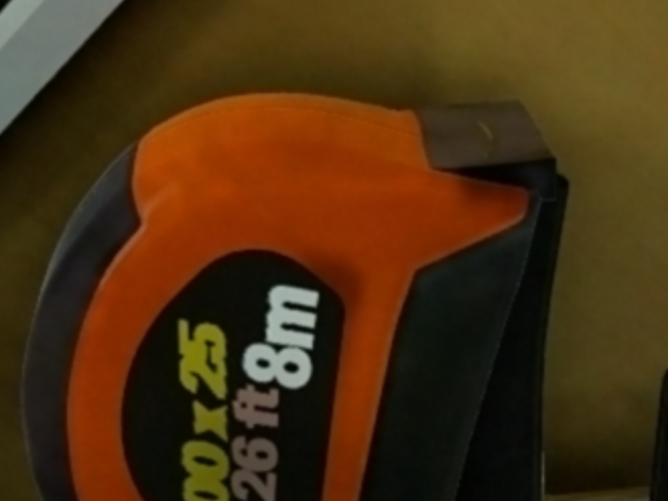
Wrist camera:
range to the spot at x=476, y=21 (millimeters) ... 177
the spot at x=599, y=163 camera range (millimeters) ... 186
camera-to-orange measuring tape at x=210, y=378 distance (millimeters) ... 145
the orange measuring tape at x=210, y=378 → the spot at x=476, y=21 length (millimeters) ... 76
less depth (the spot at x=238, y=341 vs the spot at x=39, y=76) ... spot at x=238, y=341
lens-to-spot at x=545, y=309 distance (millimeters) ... 151
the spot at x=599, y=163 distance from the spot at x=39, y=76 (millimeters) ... 97
